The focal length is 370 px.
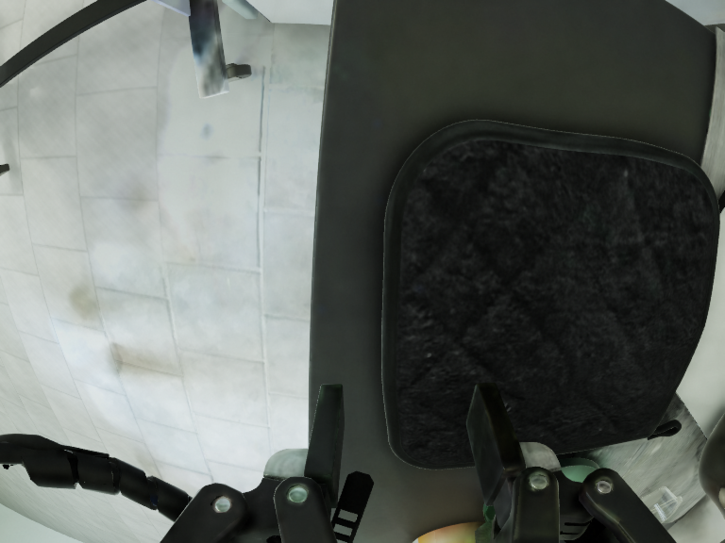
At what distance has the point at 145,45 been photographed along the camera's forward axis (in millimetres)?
699

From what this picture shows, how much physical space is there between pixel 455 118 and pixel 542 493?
117 millimetres

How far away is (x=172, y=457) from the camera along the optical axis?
4.390ft

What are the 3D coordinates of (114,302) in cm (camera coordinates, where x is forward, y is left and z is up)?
(100.8, 81.3, -10.1)

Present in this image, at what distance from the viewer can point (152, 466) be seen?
1.388m

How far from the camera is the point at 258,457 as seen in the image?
129.1 centimetres

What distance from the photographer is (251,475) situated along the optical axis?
135.1cm

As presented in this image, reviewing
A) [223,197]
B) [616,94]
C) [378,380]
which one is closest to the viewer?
[616,94]

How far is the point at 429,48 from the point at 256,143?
799 mm

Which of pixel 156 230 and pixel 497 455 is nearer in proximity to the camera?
pixel 497 455

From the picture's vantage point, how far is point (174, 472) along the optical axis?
4.571ft

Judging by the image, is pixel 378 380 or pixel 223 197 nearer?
pixel 378 380

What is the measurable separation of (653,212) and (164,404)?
58.39 inches

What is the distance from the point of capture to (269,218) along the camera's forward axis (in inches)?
35.24

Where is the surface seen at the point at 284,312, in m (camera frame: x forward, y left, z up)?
(1.006, 0.218, -0.115)

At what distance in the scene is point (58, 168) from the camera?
82.2cm

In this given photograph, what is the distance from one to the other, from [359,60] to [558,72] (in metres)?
0.072
